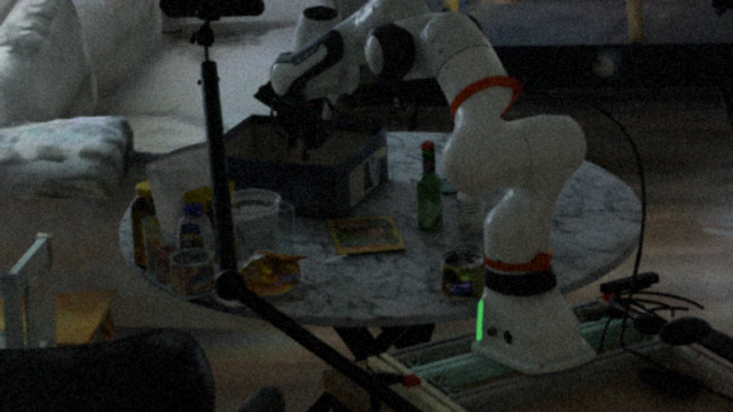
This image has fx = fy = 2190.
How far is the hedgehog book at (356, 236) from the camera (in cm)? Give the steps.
Real size ≈ 13.2 cm
Edges: (332, 239), (399, 233)
Size in pixels = √((399 − 332)² + (239 − 233)²) = 67 px
Distance from the camera = focal length × real size ÷ size in pixels = 2190 × 13.2 ÷ 67 = 431.5 cm
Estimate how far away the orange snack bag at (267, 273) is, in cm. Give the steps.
Real size ≈ 11.0 cm
Edges: (240, 268), (299, 279)
Size in pixels = √((299 − 240)² + (279 − 268)²) = 60 px
Distance from the camera = focal length × real size ÷ size in pixels = 2190 × 11.0 ÷ 60 = 401.5 cm
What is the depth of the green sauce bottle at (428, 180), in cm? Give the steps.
Real size ≈ 16.3 cm
Edges: (428, 150), (430, 231)
Size in pixels = √((430 − 428)² + (231 − 150)²) = 81 px
Distance from the camera = focal length × real size ÷ size in pixels = 2190 × 16.3 ÷ 81 = 440.7 cm
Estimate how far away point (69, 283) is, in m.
5.53
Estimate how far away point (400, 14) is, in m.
3.88
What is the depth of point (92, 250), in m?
5.47
